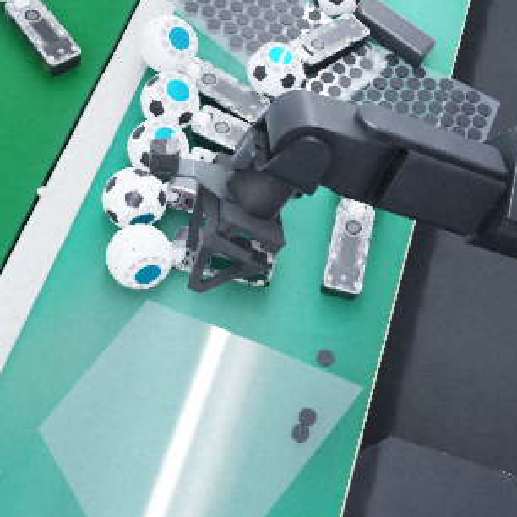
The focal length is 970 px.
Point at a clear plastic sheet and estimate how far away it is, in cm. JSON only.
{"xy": [174, 446], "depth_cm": 92.6}
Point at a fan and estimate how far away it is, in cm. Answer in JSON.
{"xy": [146, 264], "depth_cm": 96.0}
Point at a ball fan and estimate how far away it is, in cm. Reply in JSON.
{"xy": [348, 250], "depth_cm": 103.6}
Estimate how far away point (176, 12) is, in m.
1.20
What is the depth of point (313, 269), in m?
1.05
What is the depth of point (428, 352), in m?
1.88
